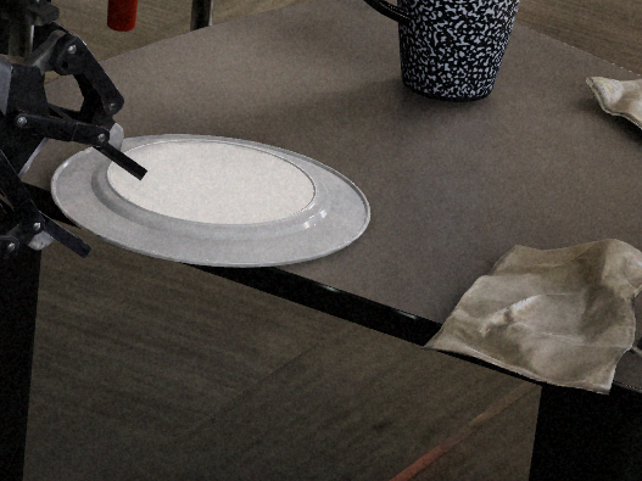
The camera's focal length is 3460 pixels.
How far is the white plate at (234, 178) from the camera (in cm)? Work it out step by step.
Actual size ~ 19.0 cm
Opposite edges: (50, 184), (370, 216)
Size in the image = sqrt((370 - 50)**2 + (216 - 184)**2) = 322 px
Distance from the camera = focal length * actual size / size in the image = 3460 * 19.0 / 322 = 204.2 cm
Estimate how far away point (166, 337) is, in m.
3.523
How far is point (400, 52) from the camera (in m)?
2.260
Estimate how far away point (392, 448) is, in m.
3.340
